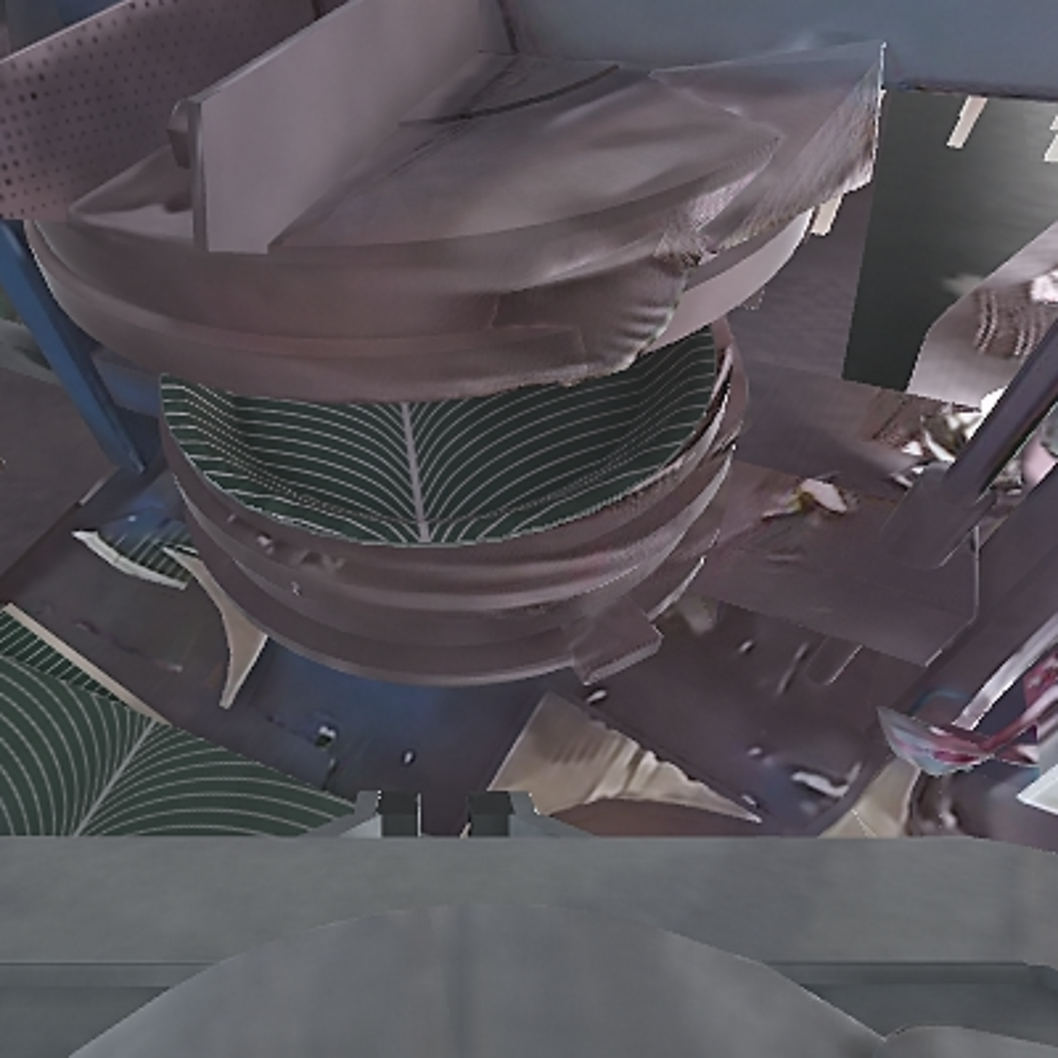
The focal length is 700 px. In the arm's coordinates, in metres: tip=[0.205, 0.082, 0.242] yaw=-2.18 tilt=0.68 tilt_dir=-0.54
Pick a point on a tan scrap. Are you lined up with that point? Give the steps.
Tan scrap: at (556, 763)
Where the gripper would land if lowered vertically: (462, 975)
Offset right in the image ≈ 0.064 m
Offset up in the image ≈ 0.114 m
Image right, in the arm's axes = (cos(yaw), sin(yaw)) = (cos(-2.18), sin(-2.18)) = (-0.572, -0.820)
Image up, in the arm's axes = (-sin(yaw), cos(yaw)) = (0.820, -0.572)
Move = offset right × image right + offset up × image up = 0.064 × (-0.572, -0.820) + 0.114 × (0.820, -0.572) = (0.057, -0.118) m
Target = tip + move = (0.205, 0.082) + (0.057, -0.118) = (0.262, -0.036) m
Length of the move = √(0.057² + (-0.118)²) = 0.131 m
Lined up (within 0.02 m)? 0.131 ≥ 0.02, so no
